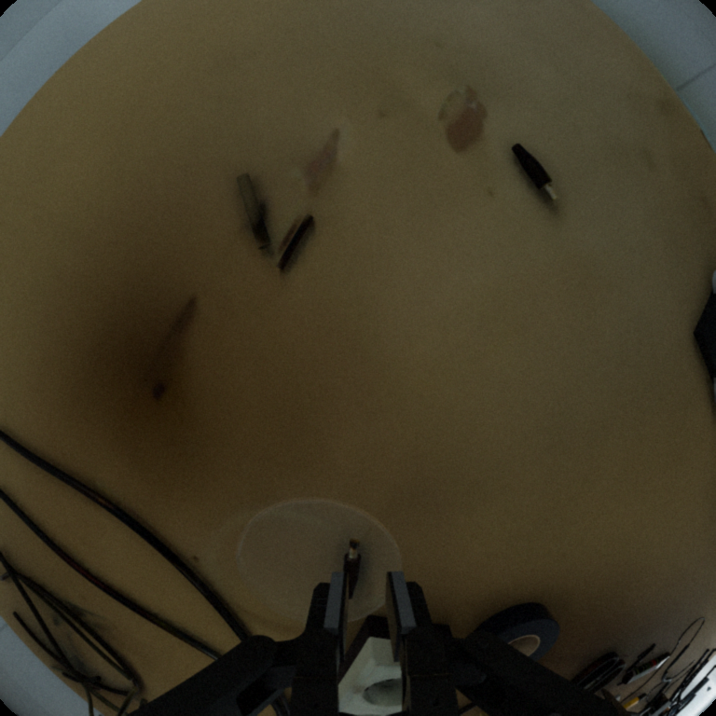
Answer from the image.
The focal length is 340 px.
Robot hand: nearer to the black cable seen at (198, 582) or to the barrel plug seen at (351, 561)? barrel plug
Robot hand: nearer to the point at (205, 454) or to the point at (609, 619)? point at (205, 454)
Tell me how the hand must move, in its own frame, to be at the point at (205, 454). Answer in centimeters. left 8.5, then up 4.8, then forward 4.6
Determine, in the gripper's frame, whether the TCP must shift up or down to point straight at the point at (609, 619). down
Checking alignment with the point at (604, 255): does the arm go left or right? right
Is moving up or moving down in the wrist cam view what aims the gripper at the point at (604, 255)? up
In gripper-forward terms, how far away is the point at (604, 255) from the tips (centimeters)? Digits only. 4.8
